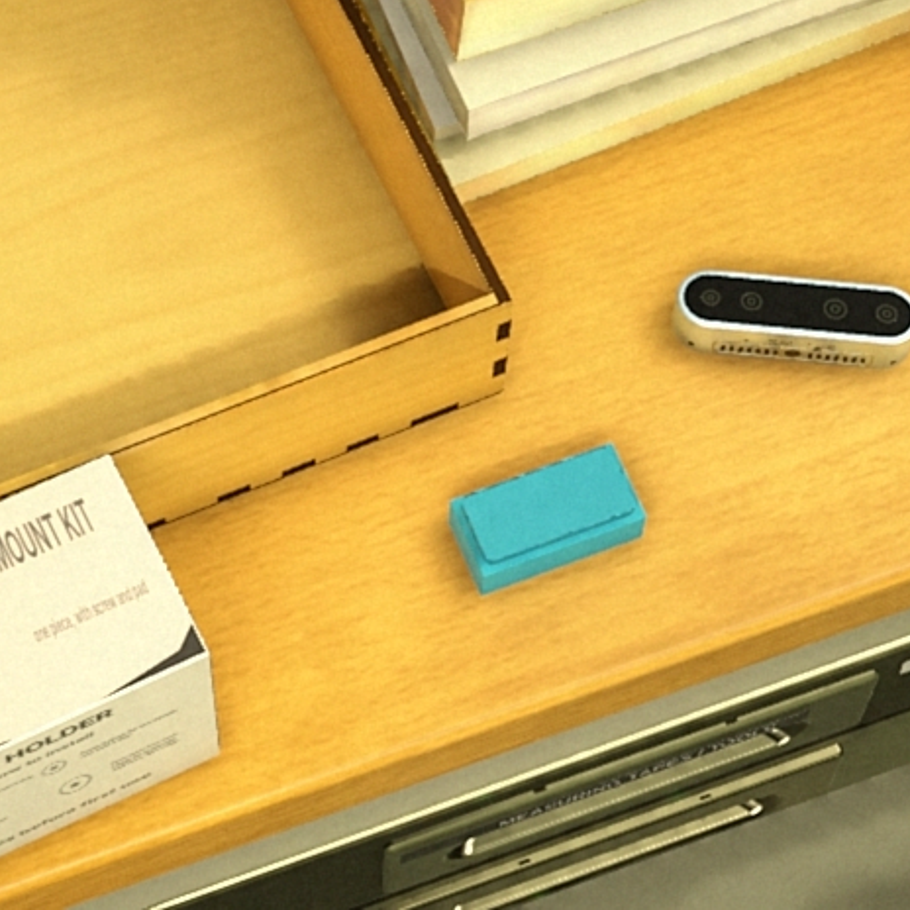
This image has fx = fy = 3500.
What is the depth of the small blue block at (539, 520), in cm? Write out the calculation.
Real size ≈ 6.6 cm
Edges: (461, 549), (633, 487)
Apparent size = √((633 - 461)² + (549 - 487)²) = 183 px
Distance = focal length · real size / apparent size = 3500 · 6.6 / 183 = 126.2 cm
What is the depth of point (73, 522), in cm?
117.8
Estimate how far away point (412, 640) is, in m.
1.258
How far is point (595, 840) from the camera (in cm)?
141.1
